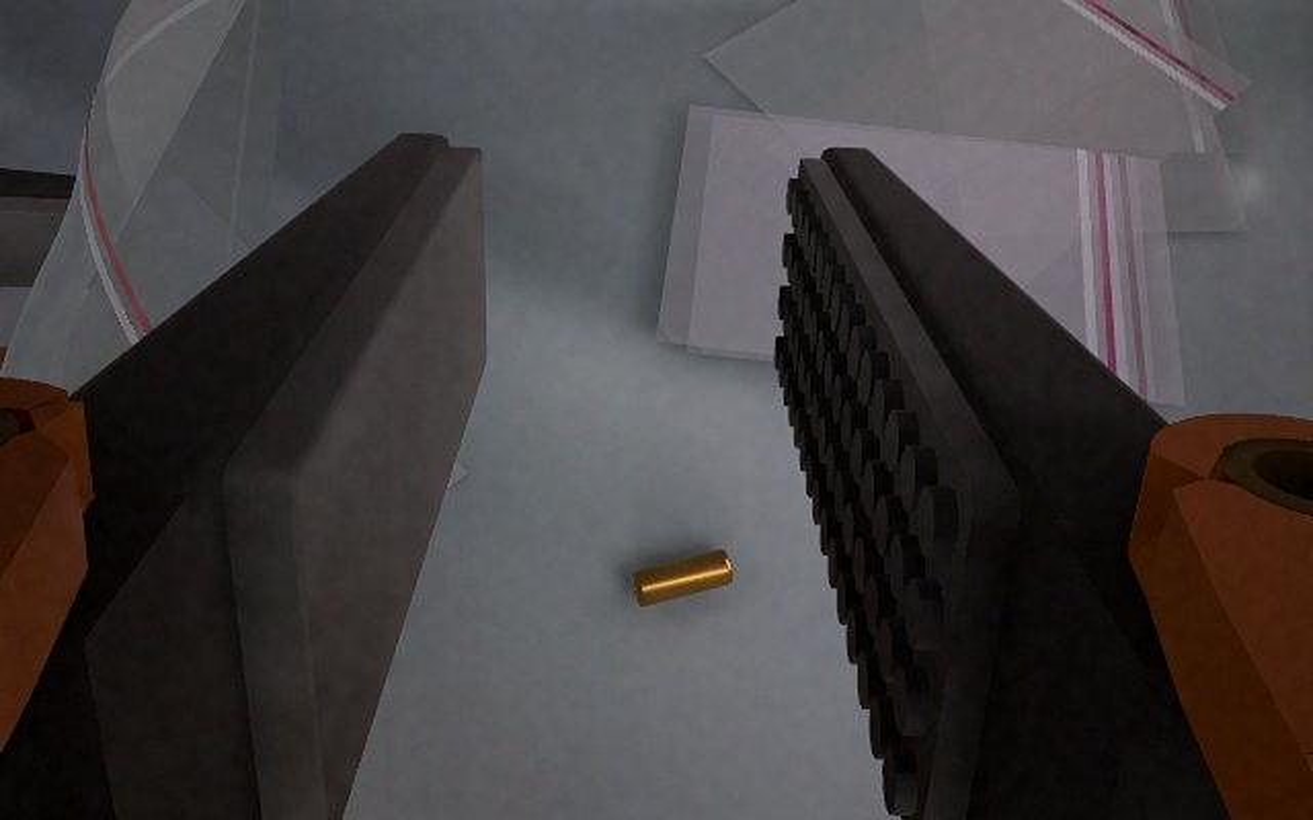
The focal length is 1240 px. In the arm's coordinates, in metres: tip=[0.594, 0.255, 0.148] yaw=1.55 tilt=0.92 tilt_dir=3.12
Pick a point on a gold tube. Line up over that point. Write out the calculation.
Gold tube: at (696, 572)
Spot straight below the gripper: (624, 704)
Offset right in the image ≈ 0.013 m
Offset up in the image ≈ 0.024 m
Image right, in the arm's axes = (cos(yaw), sin(yaw)) = (cos(1.55), sin(1.55)) = (0.021, 1.000)
Image up, in the arm's axes = (-sin(yaw), cos(yaw)) = (-1.000, 0.021)
Move = offset right × image right + offset up × image up = 0.013 × (0.021, 1.000) + 0.024 × (-1.000, 0.021) = (-0.024, 0.014) m
Goal = tip + move = (0.594, 0.255) + (-0.024, 0.014) = (0.570, 0.269) m
Length of the move = √((-0.024)² + 0.014²) = 0.028 m
Lined up to begin with (within 0.02 m)? 0.028 ≥ 0.02, so no
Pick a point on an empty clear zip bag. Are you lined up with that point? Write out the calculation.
Empty clear zip bag: at (957, 80)
Spot straight below the gripper: (624, 704)
Offset right in the image ≈ 0.079 m
Offset up in the image ≈ 0.158 m
Image right, in the arm's axes = (cos(yaw), sin(yaw)) = (cos(1.55), sin(1.55)) = (0.021, 1.000)
Image up, in the arm's axes = (-sin(yaw), cos(yaw)) = (-1.000, 0.021)
Move = offset right × image right + offset up × image up = 0.079 × (0.021, 1.000) + 0.158 × (-1.000, 0.021) = (-0.156, 0.082) m
Goal = tip + move = (0.594, 0.255) + (-0.156, 0.082) = (0.438, 0.337) m
Length of the move = √((-0.156)² + 0.082²) = 0.176 m
Lined up (within 0.02 m)? 0.176 ≥ 0.02, so no
